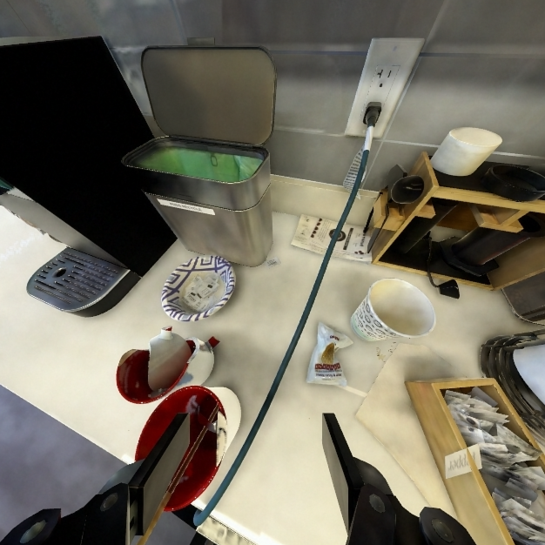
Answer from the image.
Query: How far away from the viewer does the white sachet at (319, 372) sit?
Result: 275 millimeters
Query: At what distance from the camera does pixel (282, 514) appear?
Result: 212 millimeters
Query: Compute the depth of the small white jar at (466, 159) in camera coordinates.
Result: 234 millimeters
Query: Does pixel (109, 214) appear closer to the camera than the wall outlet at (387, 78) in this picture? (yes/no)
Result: no
